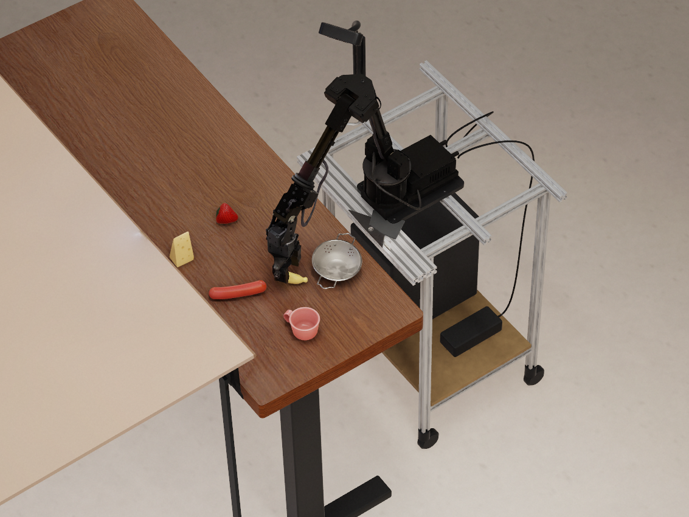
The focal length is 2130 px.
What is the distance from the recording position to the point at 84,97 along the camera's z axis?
466.2 cm

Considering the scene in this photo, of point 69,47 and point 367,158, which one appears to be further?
point 69,47

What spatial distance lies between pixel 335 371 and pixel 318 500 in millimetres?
561

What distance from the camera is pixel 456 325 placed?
16.019 ft

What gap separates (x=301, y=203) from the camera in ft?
13.516

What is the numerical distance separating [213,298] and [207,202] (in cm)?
26.7

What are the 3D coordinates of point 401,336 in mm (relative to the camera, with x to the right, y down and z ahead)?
(114, 154, 4244)

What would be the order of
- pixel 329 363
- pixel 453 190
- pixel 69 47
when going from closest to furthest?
1. pixel 329 363
2. pixel 453 190
3. pixel 69 47

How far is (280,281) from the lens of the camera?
4.264 metres

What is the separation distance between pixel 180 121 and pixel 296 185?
0.563 m

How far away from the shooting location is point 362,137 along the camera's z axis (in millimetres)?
4614

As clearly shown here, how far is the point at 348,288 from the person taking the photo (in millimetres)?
4295

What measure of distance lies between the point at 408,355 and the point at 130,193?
0.802m

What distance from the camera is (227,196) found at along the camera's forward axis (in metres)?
4.463

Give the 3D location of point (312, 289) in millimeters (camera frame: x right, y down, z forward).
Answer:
(-65, 63, 4295)

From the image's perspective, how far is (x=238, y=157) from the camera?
453.5 cm

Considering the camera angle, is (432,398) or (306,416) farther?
(432,398)
